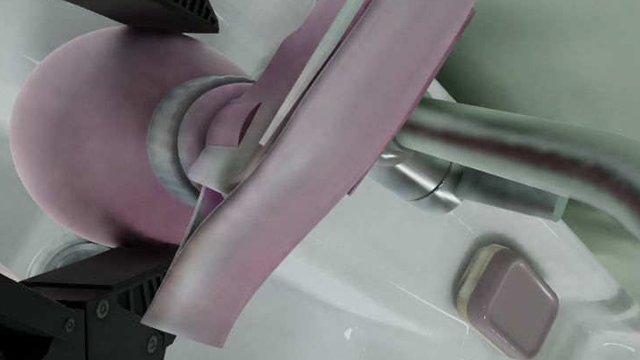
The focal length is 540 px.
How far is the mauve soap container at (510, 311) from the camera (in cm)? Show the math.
Physical size: about 6.9 cm
Edge pixels: (493, 343), (534, 269)
Size in the image = sqrt((534 - 493)^2 + (343 - 269)^2) = 85 px
Depth = focal length * physical size / size in the image = 540 * 6.9 / 85 = 43.8 cm
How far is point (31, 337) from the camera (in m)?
0.112
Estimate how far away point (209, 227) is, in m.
0.090
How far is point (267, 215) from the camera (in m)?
0.090
